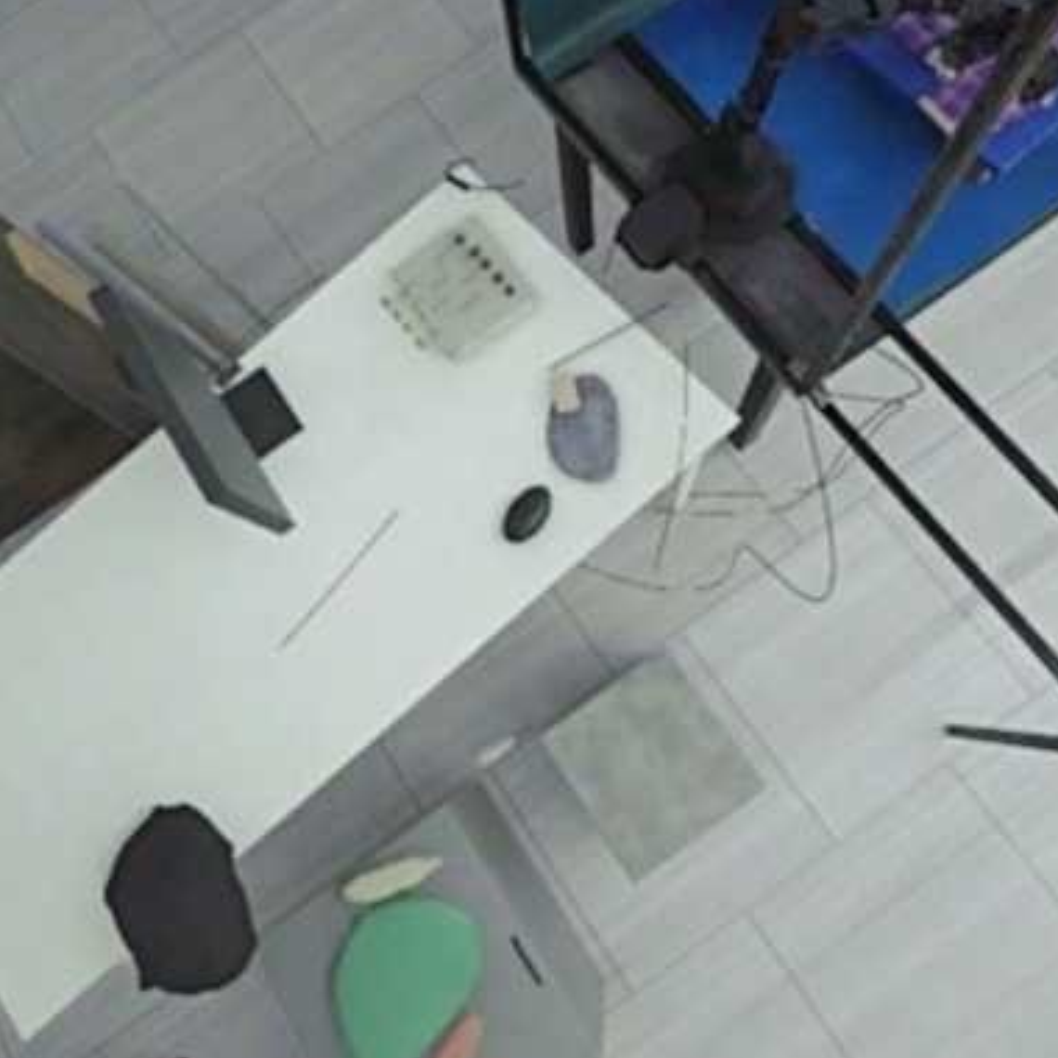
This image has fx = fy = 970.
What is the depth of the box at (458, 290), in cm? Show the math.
Actual span: about 17.7 cm
Opposite edges: (420, 317), (509, 255)
Span in the image = sqrt((509 - 420)^2 + (317 - 255)^2) = 108 px
Depth = focal length * actual span / span in the image = 970 * 17.7 / 108 = 159.0 cm
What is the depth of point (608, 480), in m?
1.48
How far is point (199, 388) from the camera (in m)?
1.38
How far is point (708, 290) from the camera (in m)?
1.53
